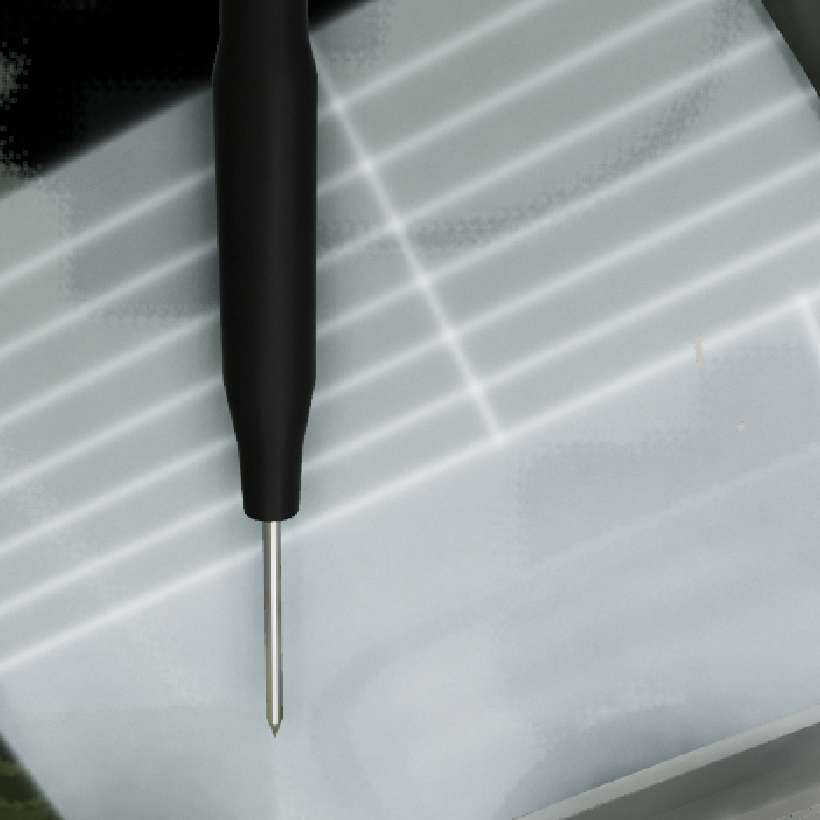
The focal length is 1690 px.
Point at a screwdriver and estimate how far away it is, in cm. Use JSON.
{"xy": [263, 90], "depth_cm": 20.3}
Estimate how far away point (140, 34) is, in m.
0.213
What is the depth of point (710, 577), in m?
0.254
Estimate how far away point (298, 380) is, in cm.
22.5
